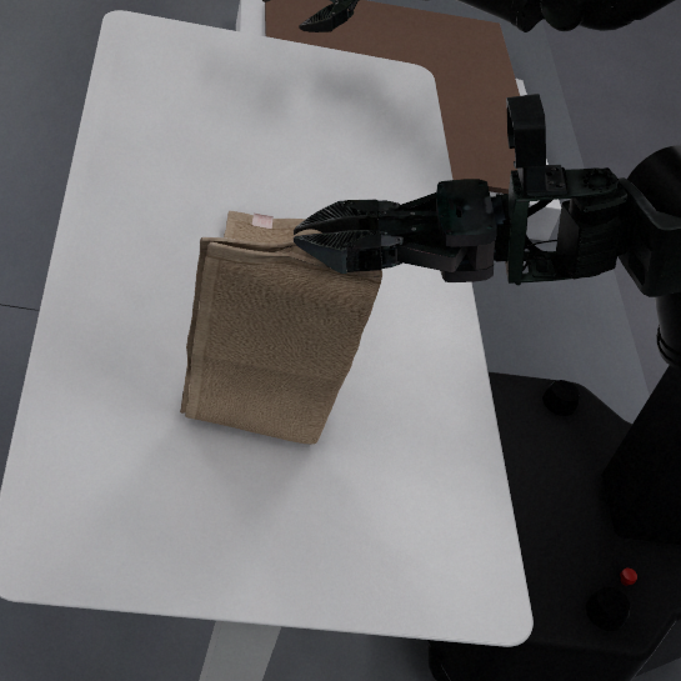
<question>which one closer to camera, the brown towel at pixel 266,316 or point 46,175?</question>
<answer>the brown towel at pixel 266,316</answer>
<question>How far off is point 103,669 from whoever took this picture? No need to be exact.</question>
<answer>6 feet</answer>
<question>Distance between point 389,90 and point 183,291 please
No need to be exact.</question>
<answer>2 feet</answer>
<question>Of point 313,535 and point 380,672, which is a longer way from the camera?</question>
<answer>point 380,672</answer>
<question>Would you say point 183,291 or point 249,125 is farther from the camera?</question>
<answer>point 249,125</answer>
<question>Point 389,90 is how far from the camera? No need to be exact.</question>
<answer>7 feet</answer>
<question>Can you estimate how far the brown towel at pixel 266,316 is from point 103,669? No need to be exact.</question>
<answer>4 feet</answer>
